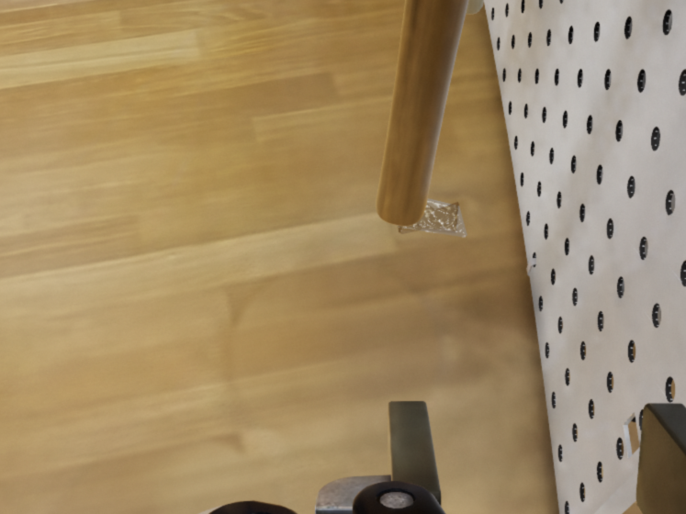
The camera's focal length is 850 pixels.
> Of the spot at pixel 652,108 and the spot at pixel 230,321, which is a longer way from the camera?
spot at pixel 230,321
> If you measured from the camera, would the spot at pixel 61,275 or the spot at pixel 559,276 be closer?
spot at pixel 559,276
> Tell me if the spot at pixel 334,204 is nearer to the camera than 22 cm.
nope
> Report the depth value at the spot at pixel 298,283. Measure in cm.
43.9
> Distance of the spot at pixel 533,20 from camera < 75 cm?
yep
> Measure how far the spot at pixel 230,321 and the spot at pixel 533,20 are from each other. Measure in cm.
21.5
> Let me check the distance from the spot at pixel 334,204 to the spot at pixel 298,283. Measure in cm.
5.3
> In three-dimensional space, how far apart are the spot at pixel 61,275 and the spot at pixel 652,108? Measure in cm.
30.2
